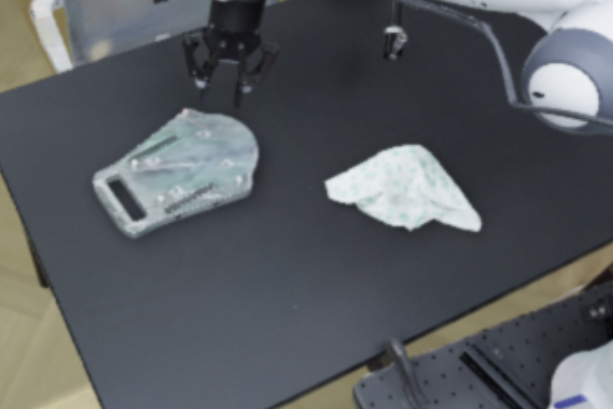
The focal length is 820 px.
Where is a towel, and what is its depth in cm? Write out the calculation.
Pixel: (405, 198)
Endpoints: (325, 184), (459, 188)
Size in pixels = √((459 − 325)² + (188 − 184)²) = 134 px
Physical size ≈ 22.3 cm
Depth = focal length × physical size ÷ size in pixels = 820 × 22.3 ÷ 134 = 136.5 cm
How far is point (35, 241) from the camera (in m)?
1.282
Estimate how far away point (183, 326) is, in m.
1.230
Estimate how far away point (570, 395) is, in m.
1.100
